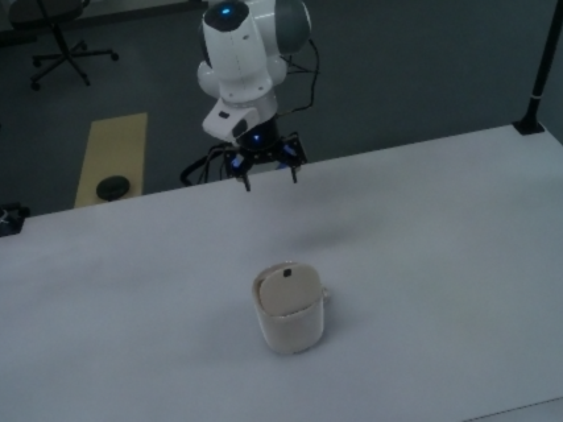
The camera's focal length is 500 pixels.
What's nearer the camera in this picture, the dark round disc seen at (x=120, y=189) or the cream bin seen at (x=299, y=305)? The cream bin.
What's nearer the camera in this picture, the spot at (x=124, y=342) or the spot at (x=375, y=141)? The spot at (x=124, y=342).
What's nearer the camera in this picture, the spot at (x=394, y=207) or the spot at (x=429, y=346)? The spot at (x=429, y=346).
